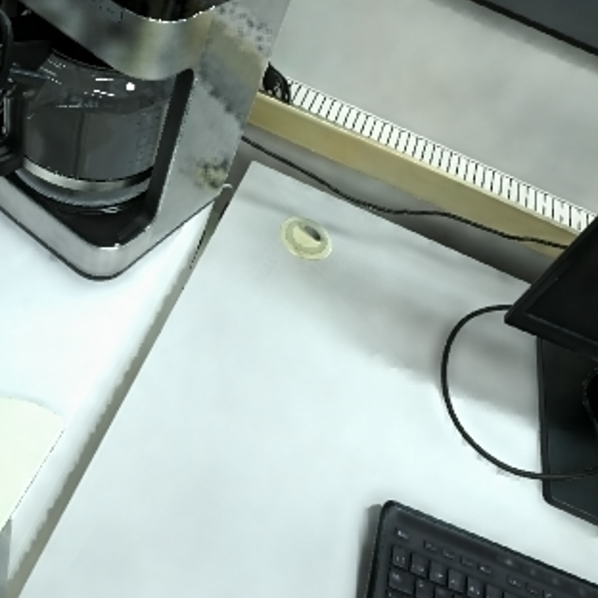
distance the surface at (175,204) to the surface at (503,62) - 465 millimeters
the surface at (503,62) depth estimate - 750 millimeters
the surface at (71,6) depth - 366 millimeters
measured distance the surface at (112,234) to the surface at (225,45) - 198 millimeters
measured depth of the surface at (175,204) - 566 millimeters
